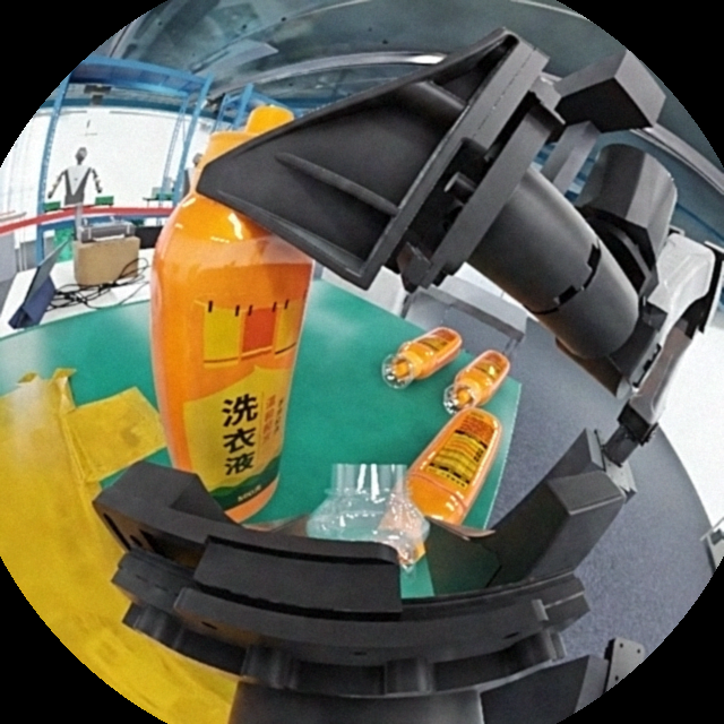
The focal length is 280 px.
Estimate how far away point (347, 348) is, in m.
0.610
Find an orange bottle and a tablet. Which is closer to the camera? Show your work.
Orange bottle: pixel (425, 348), depth ~ 55.0 cm
Tablet: pixel (50, 287), depth ~ 39.5 cm
Depths: 39.5 < 55.0
Answer: tablet
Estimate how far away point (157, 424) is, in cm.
28.4
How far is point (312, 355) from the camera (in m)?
0.542
